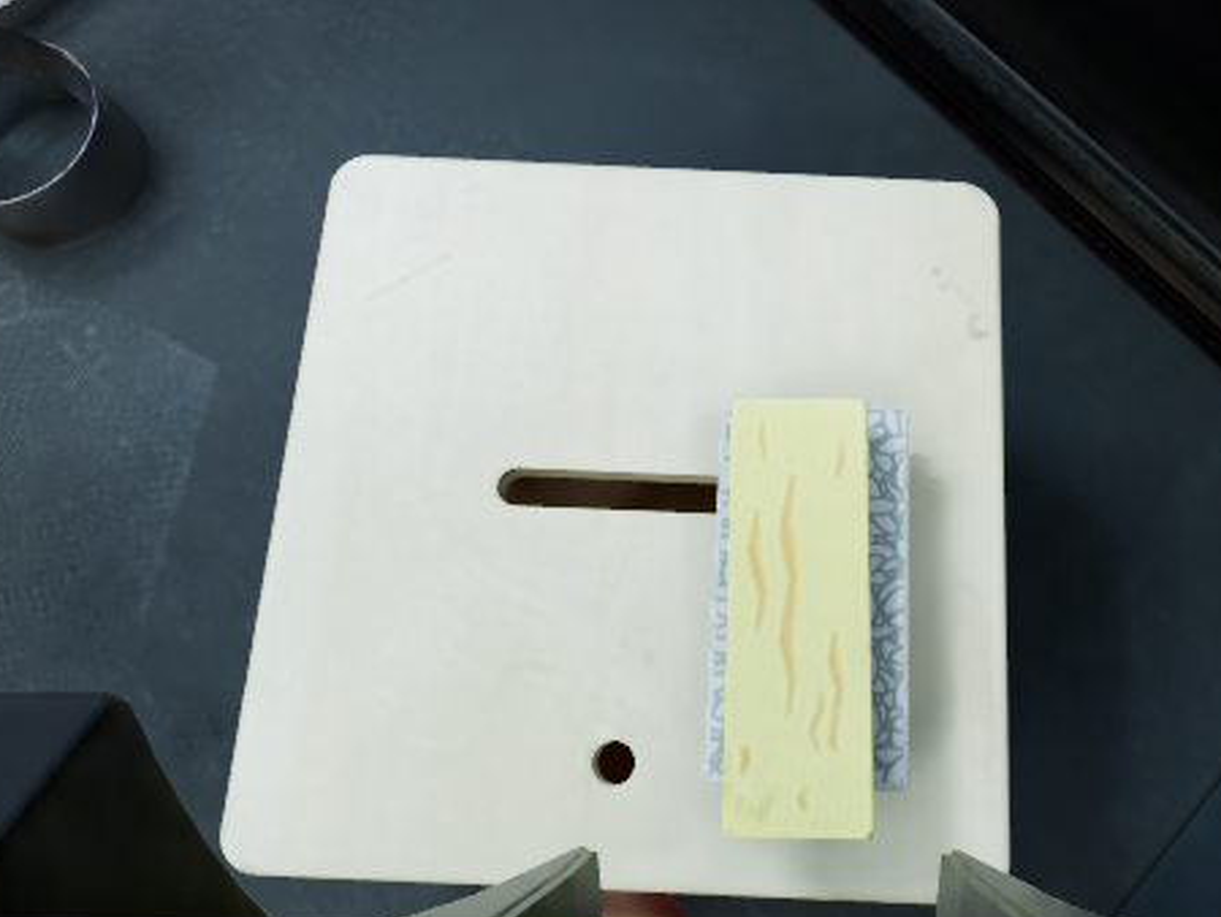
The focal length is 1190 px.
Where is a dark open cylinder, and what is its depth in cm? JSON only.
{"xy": [90, 188], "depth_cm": 36.3}
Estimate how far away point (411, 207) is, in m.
0.267
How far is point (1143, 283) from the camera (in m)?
0.379
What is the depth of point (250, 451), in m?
0.361
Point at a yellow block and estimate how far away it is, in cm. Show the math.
Location: (804, 755)
Edge pixels: (797, 398), (797, 837)
Apparent span = 837 - 398 = 439 px
Real span: about 7.5 cm
Distance = focal length * real span / apparent span = 1190 * 7.5 / 439 = 20.3 cm
